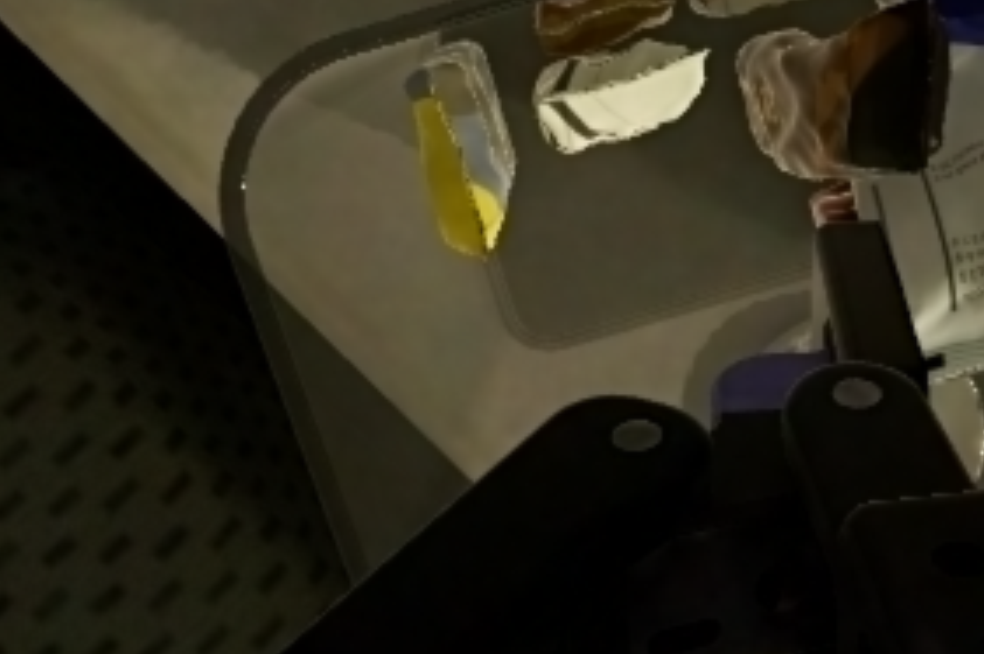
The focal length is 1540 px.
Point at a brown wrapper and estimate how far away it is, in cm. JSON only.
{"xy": [845, 82], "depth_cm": 27.5}
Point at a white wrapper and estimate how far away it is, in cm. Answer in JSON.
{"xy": [590, 110], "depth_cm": 28.1}
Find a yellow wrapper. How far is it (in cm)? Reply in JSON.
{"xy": [463, 106], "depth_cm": 28.9}
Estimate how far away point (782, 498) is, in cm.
12.3
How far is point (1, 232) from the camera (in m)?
0.47
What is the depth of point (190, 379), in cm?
49.8
